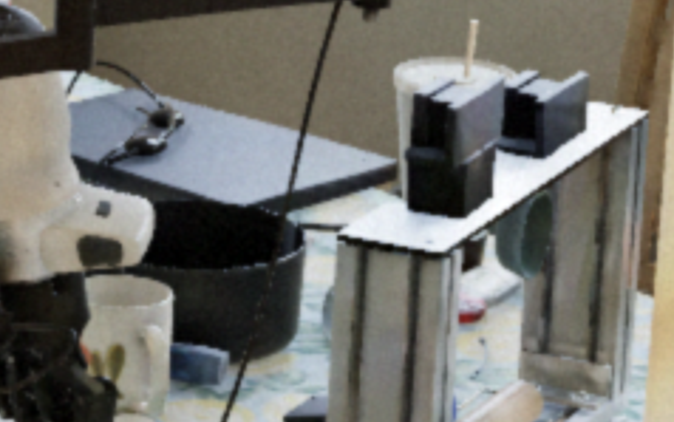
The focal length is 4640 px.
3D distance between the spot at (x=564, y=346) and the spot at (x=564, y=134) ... 0.2 m.
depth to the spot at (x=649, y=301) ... 4.0 m.
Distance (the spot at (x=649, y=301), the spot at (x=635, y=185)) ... 0.4 m.
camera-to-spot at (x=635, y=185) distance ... 3.6 m.
